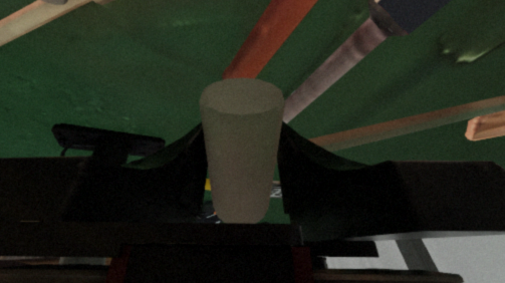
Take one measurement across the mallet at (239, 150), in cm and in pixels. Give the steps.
True size ≈ 4.5 cm
Endpoints: (206, 150), (276, 150)
Size in pixels = 276 − 206 = 70 px
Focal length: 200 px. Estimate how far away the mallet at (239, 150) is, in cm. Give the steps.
Distance from the camera = focal length × true size / size in pixels = 200 × 4.5 / 70 = 12.9 cm
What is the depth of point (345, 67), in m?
0.279
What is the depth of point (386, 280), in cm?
3.3
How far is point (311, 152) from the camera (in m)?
0.089
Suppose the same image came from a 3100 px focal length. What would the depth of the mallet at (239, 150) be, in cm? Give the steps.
Distance from the camera = focal length × true size / size in pixels = 3100 × 4.5 / 70 = 199.3 cm
